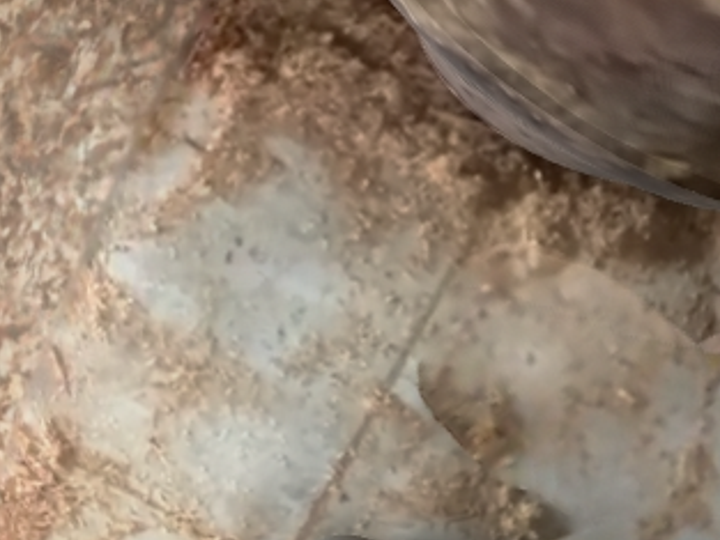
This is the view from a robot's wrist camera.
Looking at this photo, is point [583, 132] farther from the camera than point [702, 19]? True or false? true
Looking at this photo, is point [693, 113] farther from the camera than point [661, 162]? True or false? false
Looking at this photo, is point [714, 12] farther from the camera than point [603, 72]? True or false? false
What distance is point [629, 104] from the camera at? 255 mm
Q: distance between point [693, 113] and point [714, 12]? 84 mm
